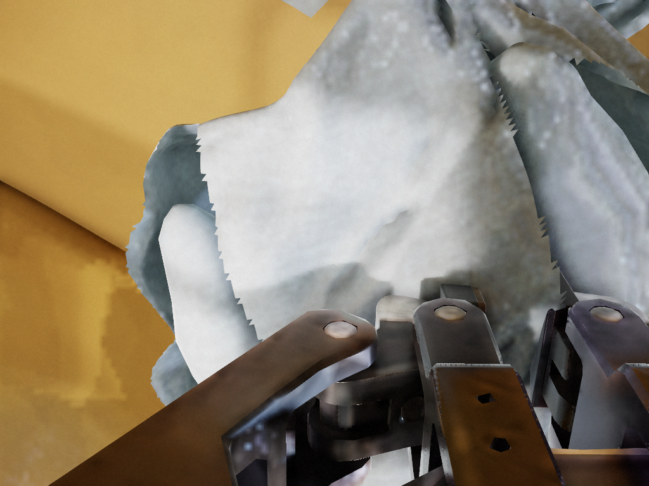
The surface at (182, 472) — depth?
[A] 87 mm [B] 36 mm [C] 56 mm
A
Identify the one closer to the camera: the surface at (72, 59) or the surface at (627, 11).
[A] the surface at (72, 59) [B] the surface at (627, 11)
B
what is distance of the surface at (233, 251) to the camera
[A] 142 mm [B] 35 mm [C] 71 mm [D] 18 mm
A
